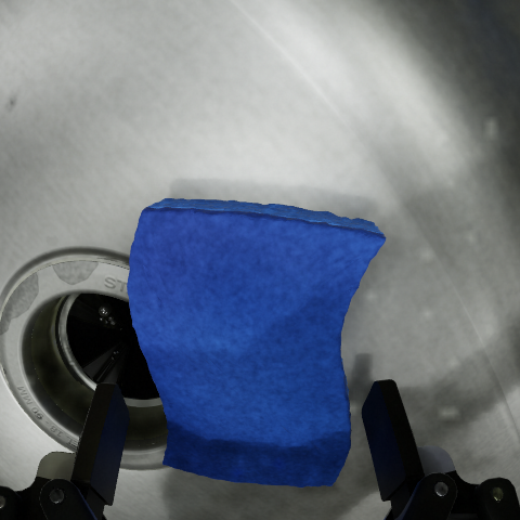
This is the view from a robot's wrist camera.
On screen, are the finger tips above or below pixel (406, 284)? below
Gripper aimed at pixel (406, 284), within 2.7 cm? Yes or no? no
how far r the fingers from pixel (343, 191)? 7.2 cm
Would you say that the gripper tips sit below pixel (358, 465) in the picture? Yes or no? no
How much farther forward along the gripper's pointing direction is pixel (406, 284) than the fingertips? 1.4 cm
